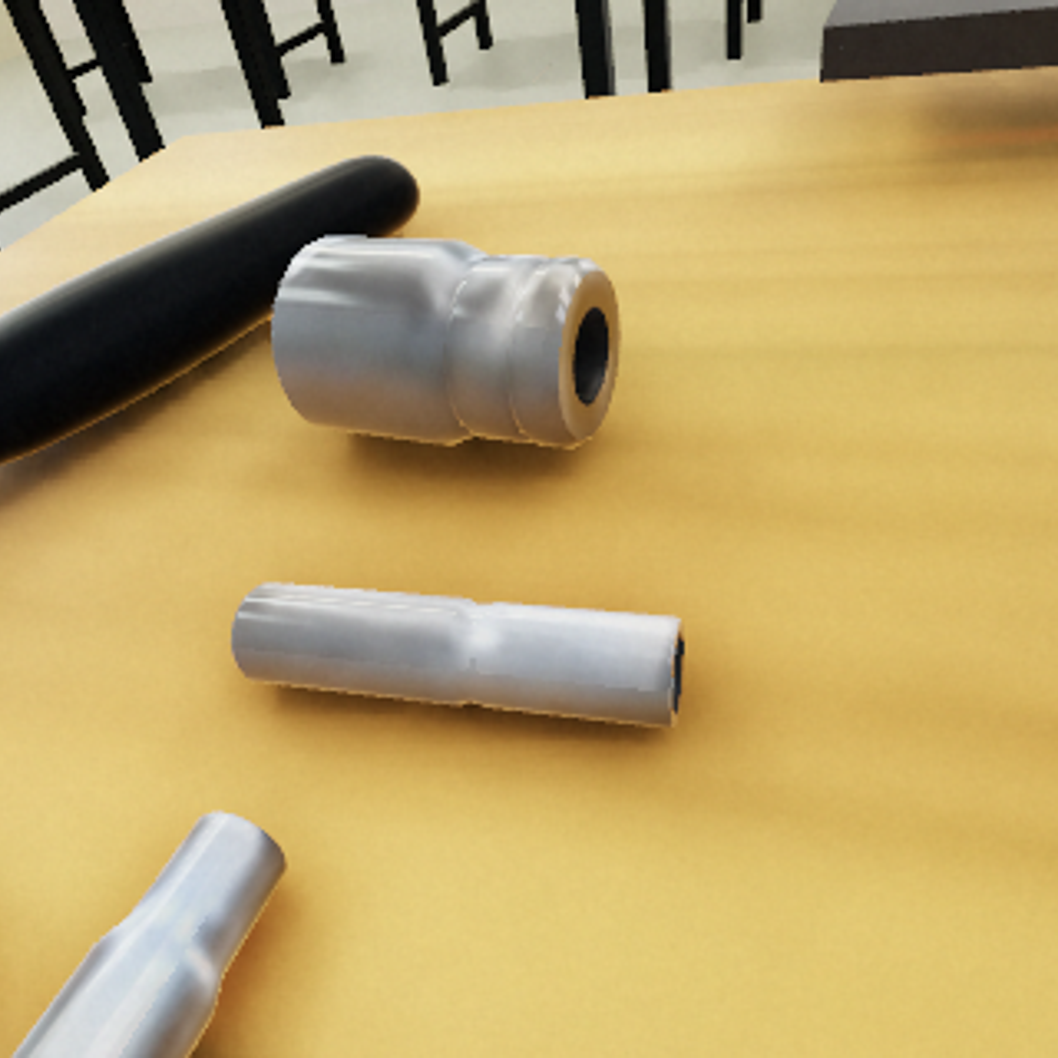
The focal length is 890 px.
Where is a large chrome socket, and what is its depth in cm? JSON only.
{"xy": [345, 332], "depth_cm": 12.6}
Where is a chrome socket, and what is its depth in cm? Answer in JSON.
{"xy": [322, 646], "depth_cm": 9.9}
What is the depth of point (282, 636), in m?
0.10
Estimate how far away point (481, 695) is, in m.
0.10
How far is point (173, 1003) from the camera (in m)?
0.07
